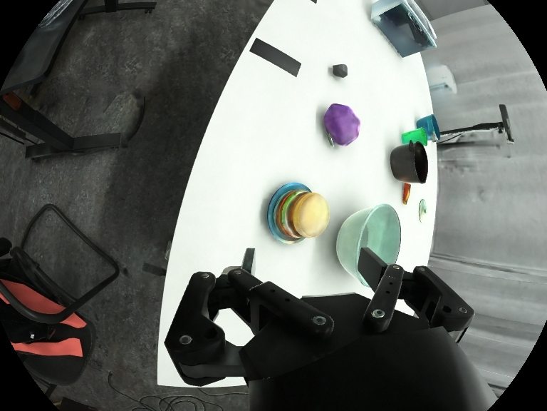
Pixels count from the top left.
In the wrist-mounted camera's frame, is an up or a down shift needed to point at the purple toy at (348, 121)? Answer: up
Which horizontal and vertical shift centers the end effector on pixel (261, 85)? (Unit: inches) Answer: left: 1.9 inches, up: 8.4 inches
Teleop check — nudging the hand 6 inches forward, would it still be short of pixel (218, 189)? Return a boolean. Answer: false
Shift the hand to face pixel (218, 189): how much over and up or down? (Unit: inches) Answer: left: 4.2 inches, up: 1.6 inches
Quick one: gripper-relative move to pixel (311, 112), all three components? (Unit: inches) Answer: right: 1.8 inches, up: 7.0 inches, forward: 9.1 inches
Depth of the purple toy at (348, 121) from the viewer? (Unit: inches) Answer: ~13.0 inches
